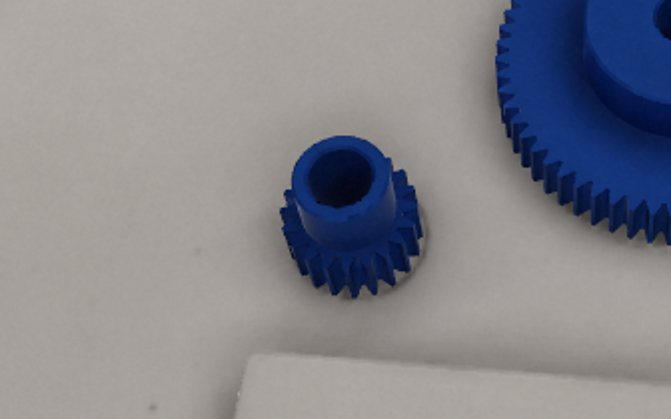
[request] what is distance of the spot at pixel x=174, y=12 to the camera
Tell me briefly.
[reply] Approximately 11.5 inches.
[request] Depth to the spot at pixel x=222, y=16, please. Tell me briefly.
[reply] Estimated at 11.4 inches.
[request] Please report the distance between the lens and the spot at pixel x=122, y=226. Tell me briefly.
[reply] 10.7 inches, roughly.
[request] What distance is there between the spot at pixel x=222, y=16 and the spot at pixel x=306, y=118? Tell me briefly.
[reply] Somewhere around 1.1 inches.
